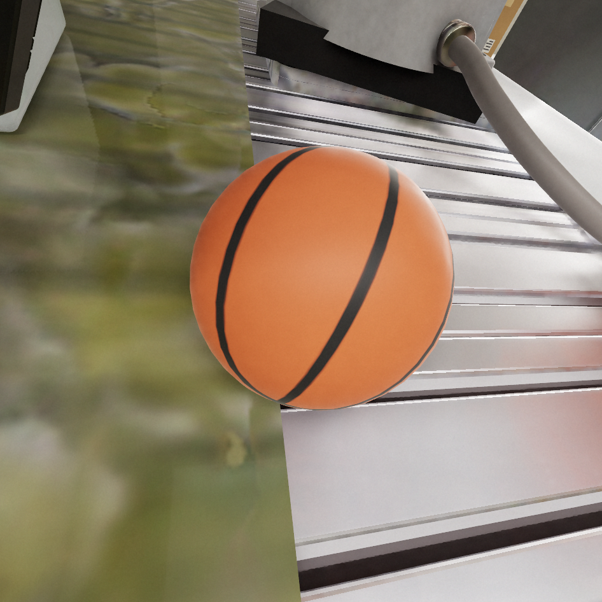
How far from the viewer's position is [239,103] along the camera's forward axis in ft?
0.69

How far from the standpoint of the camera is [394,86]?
0.757ft

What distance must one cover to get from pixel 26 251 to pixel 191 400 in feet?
0.25

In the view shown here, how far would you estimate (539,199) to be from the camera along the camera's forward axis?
0.22 metres

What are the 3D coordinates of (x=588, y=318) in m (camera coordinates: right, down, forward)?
(0.134, 0.008, 0.150)

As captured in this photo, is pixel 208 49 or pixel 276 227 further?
pixel 208 49

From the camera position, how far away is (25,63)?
7.9 cm

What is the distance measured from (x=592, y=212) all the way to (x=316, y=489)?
0.649 feet

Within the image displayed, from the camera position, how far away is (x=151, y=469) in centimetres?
7.2

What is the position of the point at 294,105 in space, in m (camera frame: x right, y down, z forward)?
(-0.005, -0.143, 0.231)

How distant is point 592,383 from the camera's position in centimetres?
13.4

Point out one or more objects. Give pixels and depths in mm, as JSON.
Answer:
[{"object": "small orange toy basketball", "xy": [361, 267], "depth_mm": 49}]

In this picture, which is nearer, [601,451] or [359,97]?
[601,451]

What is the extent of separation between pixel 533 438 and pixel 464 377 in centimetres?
2.6

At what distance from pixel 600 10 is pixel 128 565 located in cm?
75.2

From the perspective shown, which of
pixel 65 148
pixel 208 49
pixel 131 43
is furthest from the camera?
pixel 208 49

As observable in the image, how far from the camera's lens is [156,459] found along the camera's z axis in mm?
74

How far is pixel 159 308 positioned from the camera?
0.10 m
